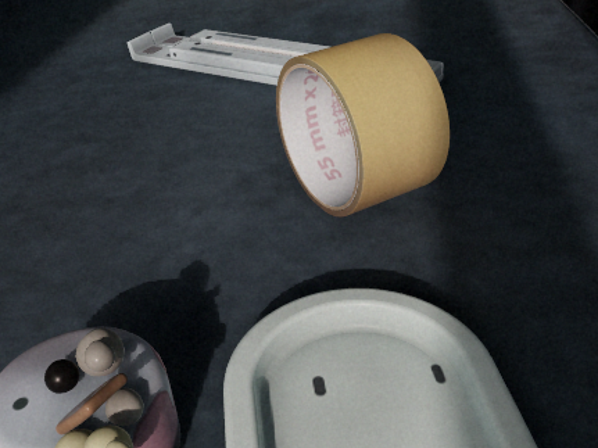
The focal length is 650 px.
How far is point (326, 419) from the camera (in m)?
0.242
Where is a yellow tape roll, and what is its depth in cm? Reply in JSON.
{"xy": [346, 149], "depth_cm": 39.9}
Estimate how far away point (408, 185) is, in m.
0.346
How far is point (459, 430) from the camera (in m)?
0.234
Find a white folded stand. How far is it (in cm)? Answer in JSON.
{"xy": [210, 57], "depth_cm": 54.8}
